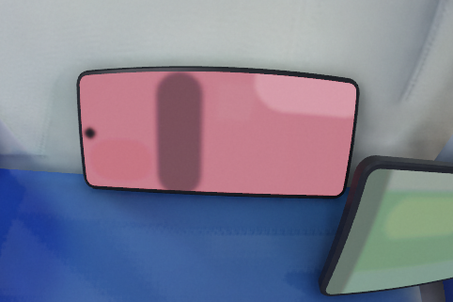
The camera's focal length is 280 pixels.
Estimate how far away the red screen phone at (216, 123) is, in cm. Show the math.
Physical size ≈ 7.4 cm
Endpoints: (214, 195), (218, 66)
Size in the image = √((218 − 214)² + (195 − 66)²) = 129 px
Depth = focal length × physical size ÷ size in the image = 280 × 7.4 ÷ 129 = 16.1 cm
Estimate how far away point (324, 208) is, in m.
0.156
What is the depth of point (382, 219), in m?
0.097
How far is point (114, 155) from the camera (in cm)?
16.0
